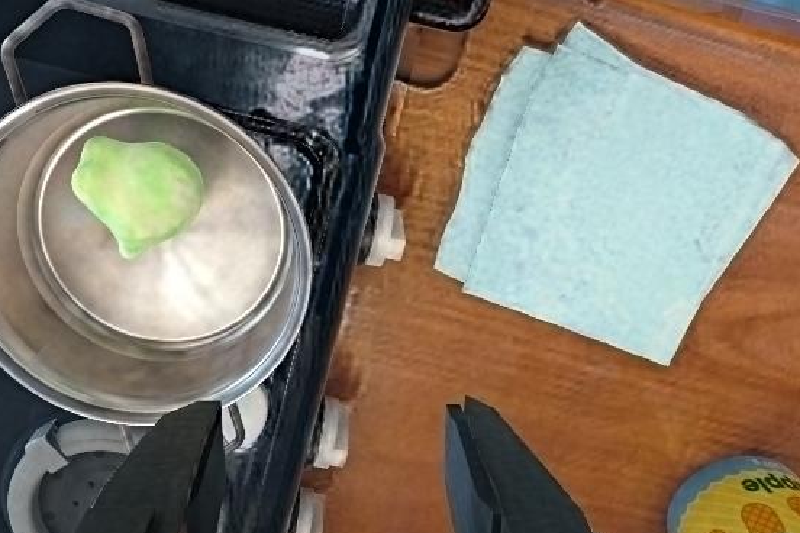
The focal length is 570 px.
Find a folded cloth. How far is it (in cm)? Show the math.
Position in the image: (576, 212)
Edges: (476, 132), (724, 269)
Span in the image = sqrt((724 - 476)^2 + (269 - 132)^2) = 283 px
Real span ≈ 12.1 cm
Distance from the camera = focal length * real span / span in the image = 570 * 12.1 / 283 = 24.4 cm
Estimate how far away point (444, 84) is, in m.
0.22
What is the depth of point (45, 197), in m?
0.18
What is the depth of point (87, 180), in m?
0.15
